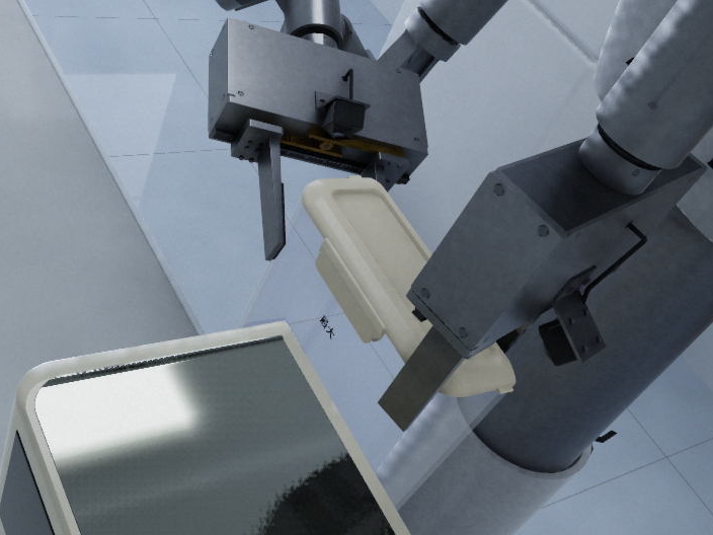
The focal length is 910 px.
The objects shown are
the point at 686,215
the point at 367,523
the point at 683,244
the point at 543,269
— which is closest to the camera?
the point at 543,269

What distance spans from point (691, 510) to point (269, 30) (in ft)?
6.259

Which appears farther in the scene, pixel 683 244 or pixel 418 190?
pixel 418 190

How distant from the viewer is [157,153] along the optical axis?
2382mm

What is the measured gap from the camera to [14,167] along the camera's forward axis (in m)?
0.957

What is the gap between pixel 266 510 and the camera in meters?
0.448

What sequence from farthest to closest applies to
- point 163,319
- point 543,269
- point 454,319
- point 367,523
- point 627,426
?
point 627,426, point 163,319, point 367,523, point 454,319, point 543,269

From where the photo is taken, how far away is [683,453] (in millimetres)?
2346

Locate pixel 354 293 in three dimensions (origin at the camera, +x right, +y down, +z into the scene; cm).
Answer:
(-0.1, 1.6, 55.5)

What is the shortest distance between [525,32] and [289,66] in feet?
5.095

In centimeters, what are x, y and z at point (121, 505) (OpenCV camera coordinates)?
(-11.1, 11.2, 41.8)

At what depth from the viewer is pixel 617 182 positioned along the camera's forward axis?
17.22 inches

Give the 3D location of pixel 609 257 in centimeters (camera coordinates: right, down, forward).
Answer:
(13.7, -0.5, 50.4)

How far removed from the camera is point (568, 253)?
0.420 metres

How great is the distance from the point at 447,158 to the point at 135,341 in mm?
1619

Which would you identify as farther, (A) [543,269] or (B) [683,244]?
(B) [683,244]

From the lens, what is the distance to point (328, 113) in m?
0.657

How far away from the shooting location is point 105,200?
976 mm

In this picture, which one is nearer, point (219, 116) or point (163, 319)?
point (219, 116)

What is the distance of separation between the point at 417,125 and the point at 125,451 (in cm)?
37.8

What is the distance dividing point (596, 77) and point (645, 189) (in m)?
0.289

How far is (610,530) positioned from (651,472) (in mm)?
257

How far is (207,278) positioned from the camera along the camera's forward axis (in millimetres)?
2129
